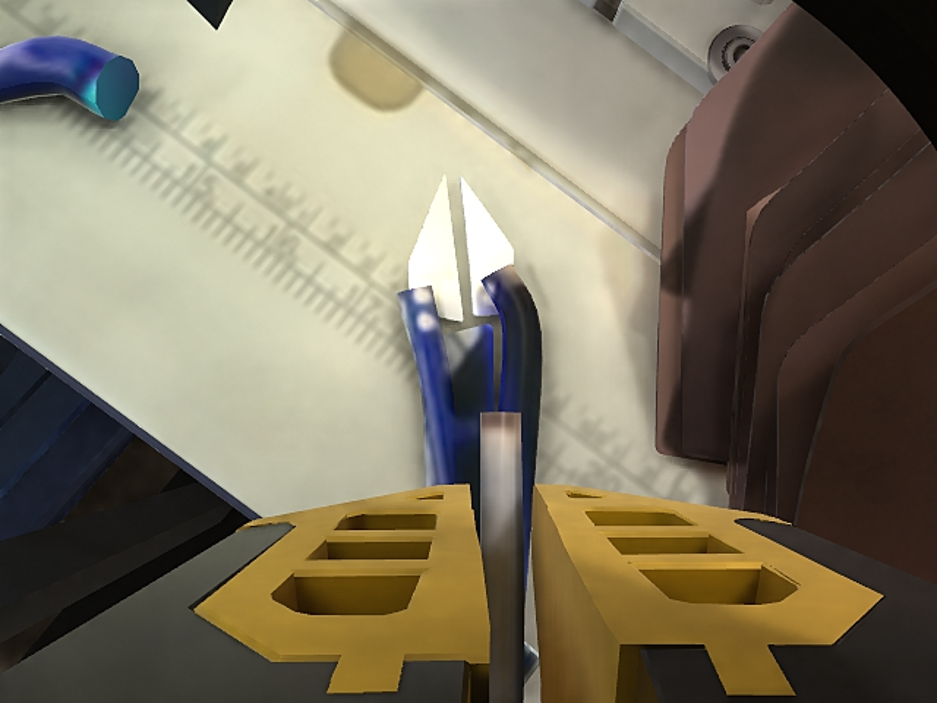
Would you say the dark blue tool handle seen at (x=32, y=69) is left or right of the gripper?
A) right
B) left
B
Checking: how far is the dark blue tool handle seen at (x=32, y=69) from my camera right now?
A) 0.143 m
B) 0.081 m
A
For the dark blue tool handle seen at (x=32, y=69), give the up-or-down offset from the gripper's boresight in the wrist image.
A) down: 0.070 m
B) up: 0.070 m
B
